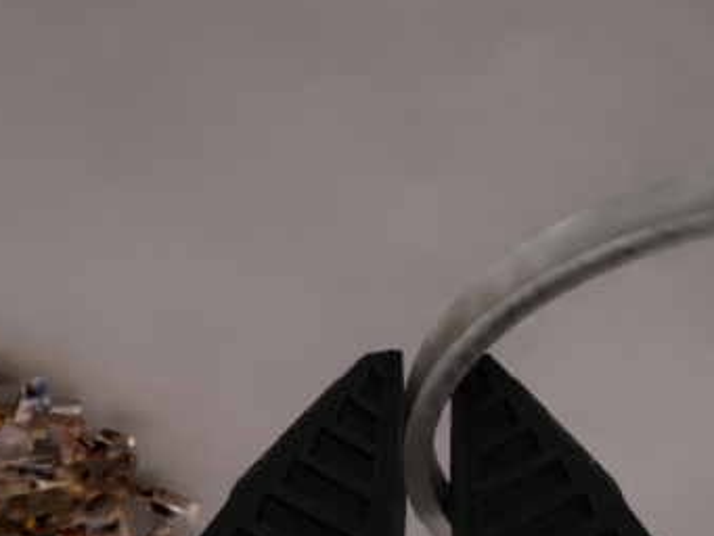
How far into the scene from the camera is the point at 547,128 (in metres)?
0.154

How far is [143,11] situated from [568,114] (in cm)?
6.5

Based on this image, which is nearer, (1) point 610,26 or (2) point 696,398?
(1) point 610,26

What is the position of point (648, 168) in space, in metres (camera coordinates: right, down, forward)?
(0.047, -0.016, 0.159)

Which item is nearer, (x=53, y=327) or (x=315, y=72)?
(x=315, y=72)

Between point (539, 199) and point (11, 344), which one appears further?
point (11, 344)

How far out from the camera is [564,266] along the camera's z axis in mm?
96

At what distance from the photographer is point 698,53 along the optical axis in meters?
0.143

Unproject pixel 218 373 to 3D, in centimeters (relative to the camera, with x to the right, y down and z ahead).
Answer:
(-2.7, 2.1, 20.2)

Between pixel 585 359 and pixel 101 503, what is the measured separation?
0.103m

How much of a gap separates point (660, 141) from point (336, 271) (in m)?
0.061

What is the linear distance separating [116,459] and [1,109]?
0.083 m

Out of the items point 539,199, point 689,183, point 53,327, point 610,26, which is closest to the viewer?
point 689,183

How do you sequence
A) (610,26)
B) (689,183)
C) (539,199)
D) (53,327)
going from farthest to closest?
(53,327) → (539,199) → (610,26) → (689,183)

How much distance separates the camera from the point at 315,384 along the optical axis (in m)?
0.203

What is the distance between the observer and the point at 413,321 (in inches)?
7.41

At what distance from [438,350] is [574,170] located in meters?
0.064

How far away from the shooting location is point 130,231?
0.576ft

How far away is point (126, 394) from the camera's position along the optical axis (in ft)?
0.685

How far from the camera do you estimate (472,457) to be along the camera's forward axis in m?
0.105

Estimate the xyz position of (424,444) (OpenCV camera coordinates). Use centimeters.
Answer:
(0.8, 2.1, 11.7)

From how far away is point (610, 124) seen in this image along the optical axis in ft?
0.502
